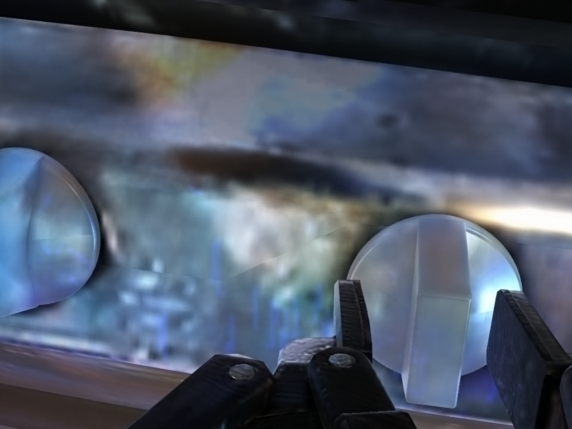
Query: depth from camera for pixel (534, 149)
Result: 18.6 centimeters
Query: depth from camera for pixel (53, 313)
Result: 20.6 centimeters
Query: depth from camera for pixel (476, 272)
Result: 17.5 centimeters
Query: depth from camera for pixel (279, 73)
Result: 20.3 centimeters
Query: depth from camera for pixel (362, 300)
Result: 15.0 centimeters
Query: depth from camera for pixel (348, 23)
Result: 20.7 centimeters
